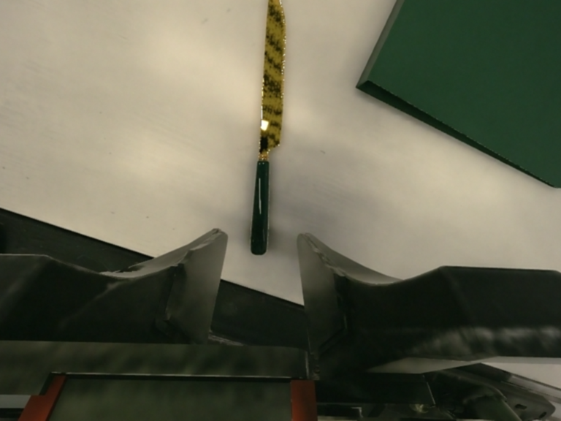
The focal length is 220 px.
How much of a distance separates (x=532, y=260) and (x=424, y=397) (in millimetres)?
266

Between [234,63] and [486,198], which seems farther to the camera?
[486,198]

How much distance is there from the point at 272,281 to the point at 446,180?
0.597ft

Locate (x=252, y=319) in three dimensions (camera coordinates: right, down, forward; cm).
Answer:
(-3.1, 11.3, 22.7)

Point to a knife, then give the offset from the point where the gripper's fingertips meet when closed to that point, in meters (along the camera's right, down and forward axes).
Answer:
(273, 82), offset (0.006, -0.107, 0.021)

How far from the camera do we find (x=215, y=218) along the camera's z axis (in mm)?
195

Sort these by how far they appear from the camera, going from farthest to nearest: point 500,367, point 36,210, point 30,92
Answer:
point 500,367 → point 36,210 → point 30,92

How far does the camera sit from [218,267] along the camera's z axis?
12.7 centimetres

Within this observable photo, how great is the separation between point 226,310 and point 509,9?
1.034 ft

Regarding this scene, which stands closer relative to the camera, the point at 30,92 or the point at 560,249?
the point at 30,92

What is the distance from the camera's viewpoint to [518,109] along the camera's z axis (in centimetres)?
17.5

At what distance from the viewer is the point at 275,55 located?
160mm

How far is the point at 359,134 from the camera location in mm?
184

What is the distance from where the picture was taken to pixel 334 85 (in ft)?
0.56

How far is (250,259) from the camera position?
8.24 inches

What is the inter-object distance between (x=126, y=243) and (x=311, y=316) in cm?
17.9

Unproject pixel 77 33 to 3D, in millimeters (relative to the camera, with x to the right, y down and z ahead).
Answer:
(-144, -124, 148)

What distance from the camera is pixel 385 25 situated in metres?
0.16
